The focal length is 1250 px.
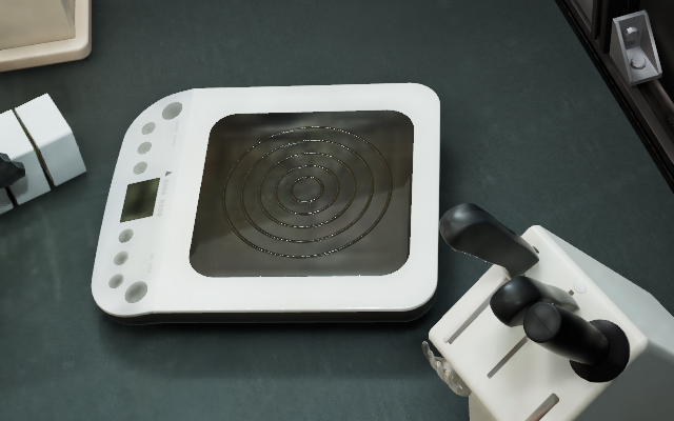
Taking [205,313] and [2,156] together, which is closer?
[205,313]

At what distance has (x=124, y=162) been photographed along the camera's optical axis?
0.698 m

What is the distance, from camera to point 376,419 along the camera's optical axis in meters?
0.607

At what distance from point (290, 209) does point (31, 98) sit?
0.710 feet

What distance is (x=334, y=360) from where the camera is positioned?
0.630 meters

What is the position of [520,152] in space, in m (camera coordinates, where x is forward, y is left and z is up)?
(0.704, -0.104, 0.033)

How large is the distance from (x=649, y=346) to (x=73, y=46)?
45.0cm

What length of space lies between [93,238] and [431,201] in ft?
0.634

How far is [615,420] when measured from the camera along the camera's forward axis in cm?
49.2

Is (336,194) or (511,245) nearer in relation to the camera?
(511,245)

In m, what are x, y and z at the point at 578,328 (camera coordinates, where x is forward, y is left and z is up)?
(0.433, -0.084, -0.041)

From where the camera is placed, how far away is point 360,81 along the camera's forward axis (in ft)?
2.467

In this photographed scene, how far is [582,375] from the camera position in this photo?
1.532ft

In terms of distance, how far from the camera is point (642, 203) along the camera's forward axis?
672 mm

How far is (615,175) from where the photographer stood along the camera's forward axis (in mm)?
686

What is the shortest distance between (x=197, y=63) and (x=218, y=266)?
0.622 ft

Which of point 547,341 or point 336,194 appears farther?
point 336,194

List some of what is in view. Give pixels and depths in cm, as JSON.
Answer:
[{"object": "knife", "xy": [473, 234], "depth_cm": 45.9}, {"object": "sharpening steel", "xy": [602, 351], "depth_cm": 45.4}, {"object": "white kitchen appliance", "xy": [195, 181], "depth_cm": 67.0}]
